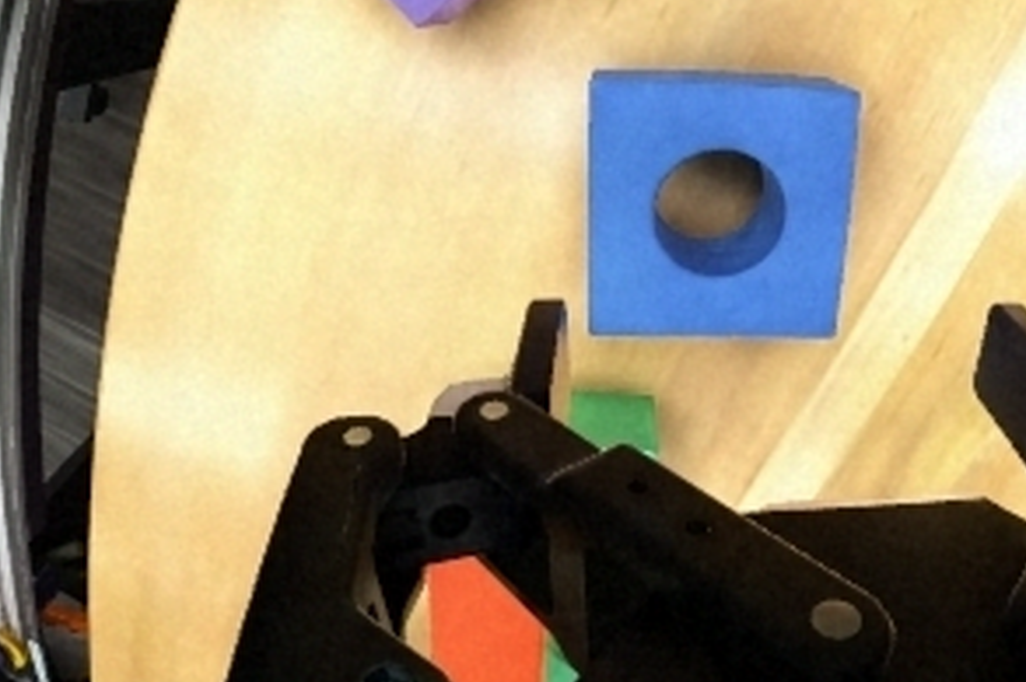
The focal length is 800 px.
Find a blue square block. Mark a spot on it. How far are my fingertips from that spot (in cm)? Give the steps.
Where the fingertips would meet: pixel (775, 311), depth ≈ 16.5 cm
Blue square block: pixel (751, 288), depth ≈ 22.9 cm
Ahead = object depth - fingertip depth = 22.9 - 16.5 = 6.4 cm
Right of the fingertips ≈ 0.6 cm
Down from the fingertips ≈ -1.0 cm
Total distance = √(ahead² + right² + down²) = √(6.4² + 0.6² + (-1.0)²) = 6.5 cm
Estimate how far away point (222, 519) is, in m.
0.315
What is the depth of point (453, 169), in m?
0.251
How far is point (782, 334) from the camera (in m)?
0.236
